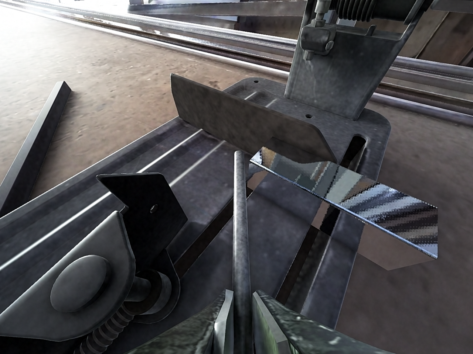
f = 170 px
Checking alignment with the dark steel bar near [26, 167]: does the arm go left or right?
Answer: Left, no doubt.
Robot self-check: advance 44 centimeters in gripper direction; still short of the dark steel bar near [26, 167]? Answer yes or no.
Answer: no
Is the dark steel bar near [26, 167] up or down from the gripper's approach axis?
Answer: Go up.
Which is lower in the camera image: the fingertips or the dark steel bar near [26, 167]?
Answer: In the camera image, the fingertips appear lower than the dark steel bar near [26, 167].
